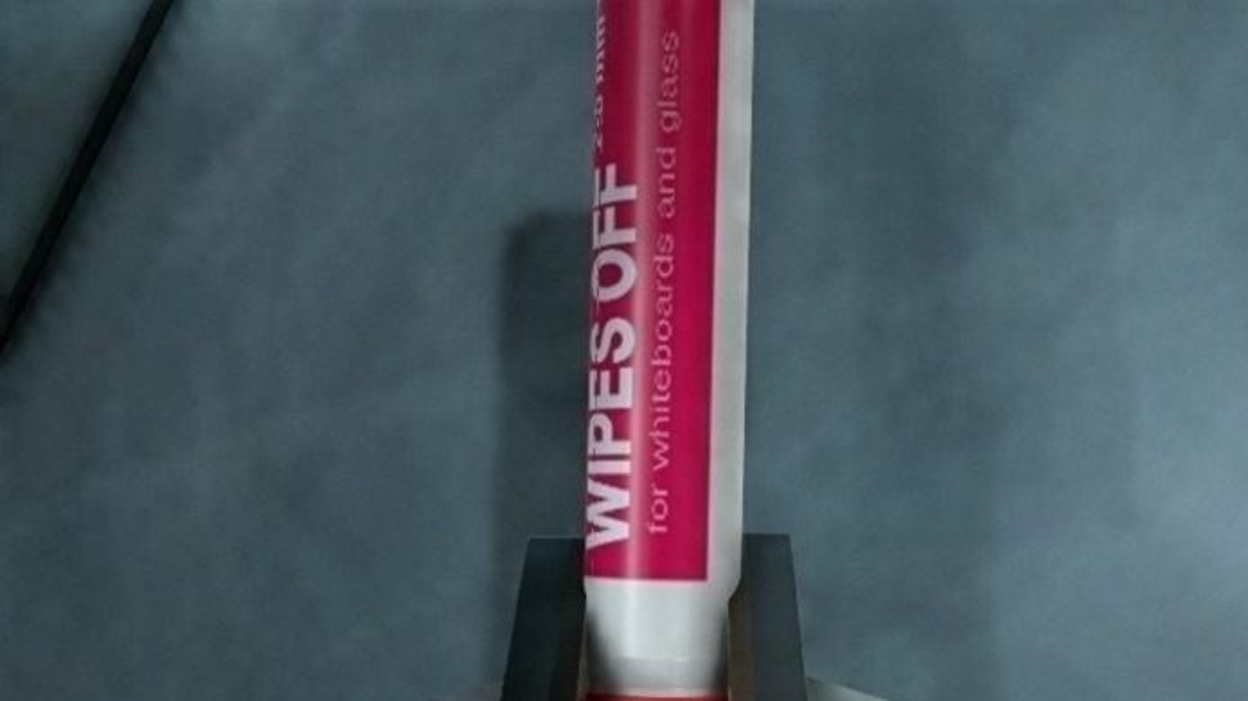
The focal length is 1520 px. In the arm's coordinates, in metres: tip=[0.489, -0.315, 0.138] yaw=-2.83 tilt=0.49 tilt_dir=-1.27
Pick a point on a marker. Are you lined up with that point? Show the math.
Marker: pixel (650, 74)
Going straight down, the gripper lands at: (665, 553)
Gap right in the image: about 0.000 m
Gap up in the image: about 0.058 m
Image right, in the arm's axes = (cos(yaw), sin(yaw)) = (cos(-2.83), sin(-2.83)) = (-0.952, -0.307)
Image up, in the arm's axes = (-sin(yaw), cos(yaw)) = (0.307, -0.952)
Move = gap right * image right + gap up * image up = 0.000 * (-0.952, -0.307) + 0.058 * (0.307, -0.952) = (0.018, -0.055) m
Target = tip + move = (0.489, -0.315) + (0.018, -0.055) = (0.507, -0.370) m
Length of the move = sqrt(0.018^2 + (-0.055)^2) = 0.058 m
Lined up (within 0.02 m)? 0.058 >= 0.02, so no
